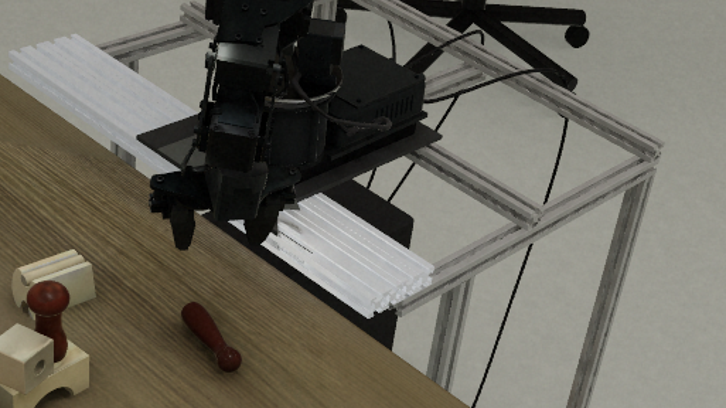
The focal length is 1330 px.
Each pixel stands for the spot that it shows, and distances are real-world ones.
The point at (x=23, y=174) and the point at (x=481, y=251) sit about 40.2 centimetres from each other.
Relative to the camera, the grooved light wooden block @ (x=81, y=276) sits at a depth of 101.3 centimetres.
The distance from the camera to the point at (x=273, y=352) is 100.5 centimetres.
